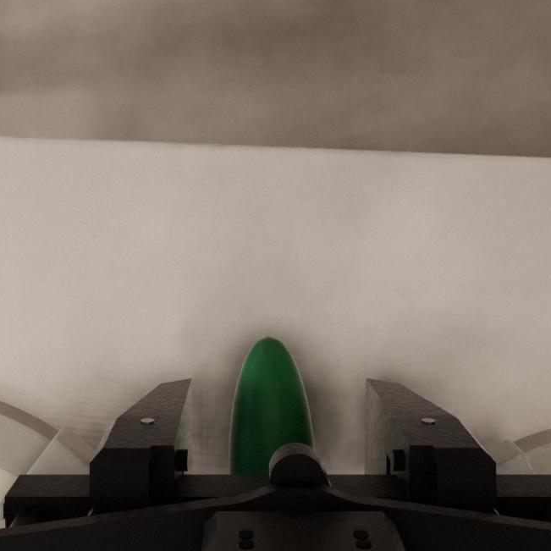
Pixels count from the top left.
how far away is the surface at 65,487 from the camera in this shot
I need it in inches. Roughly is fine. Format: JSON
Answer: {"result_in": 6}
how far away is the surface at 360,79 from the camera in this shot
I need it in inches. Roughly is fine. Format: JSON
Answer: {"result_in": 31}
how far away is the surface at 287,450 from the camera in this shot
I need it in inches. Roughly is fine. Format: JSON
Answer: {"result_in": 5}
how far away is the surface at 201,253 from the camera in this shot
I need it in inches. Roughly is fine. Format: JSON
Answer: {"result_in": 8}
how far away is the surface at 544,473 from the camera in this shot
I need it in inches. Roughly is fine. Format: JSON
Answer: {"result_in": 8}
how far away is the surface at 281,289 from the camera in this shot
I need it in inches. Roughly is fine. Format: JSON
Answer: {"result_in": 8}
